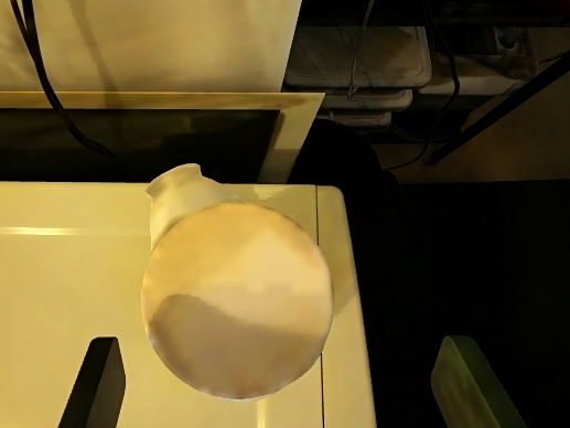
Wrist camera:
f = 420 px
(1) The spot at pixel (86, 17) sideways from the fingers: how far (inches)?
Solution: I'd say 5.0 inches left.
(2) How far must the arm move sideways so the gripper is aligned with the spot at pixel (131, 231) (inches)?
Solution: Just about 4.1 inches left.
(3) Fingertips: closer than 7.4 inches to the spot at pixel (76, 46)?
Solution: Nope.
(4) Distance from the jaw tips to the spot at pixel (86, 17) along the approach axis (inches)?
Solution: Around 10.2 inches forward.
